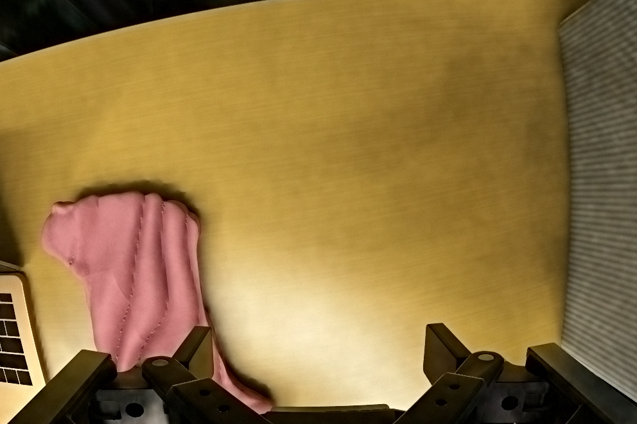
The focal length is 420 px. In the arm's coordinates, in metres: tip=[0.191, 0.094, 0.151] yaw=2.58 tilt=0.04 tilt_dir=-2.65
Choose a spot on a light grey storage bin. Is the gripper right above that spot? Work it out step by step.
Light grey storage bin: at (628, 140)
Where the gripper would land: (305, 265)
Gap right in the image ~ 0.266 m
Gap up in the image ~ 0.099 m
Image right, in the arm's axes = (cos(yaw), sin(yaw)) = (cos(2.58), sin(2.58)) = (-0.846, 0.533)
Image up, in the arm's axes = (-sin(yaw), cos(yaw)) = (-0.533, -0.846)
Move = gap right * image right + gap up * image up = 0.266 * (-0.846, 0.533) + 0.099 * (-0.533, -0.846) = (-0.278, 0.058) m
New position = tip + move = (0.191, 0.094) + (-0.278, 0.058) = (-0.087, 0.152) m
Length of the move = sqrt((-0.278)**2 + 0.058**2) = 0.284 m
Lined up (within 0.02 m)? 0.284 >= 0.02, so no
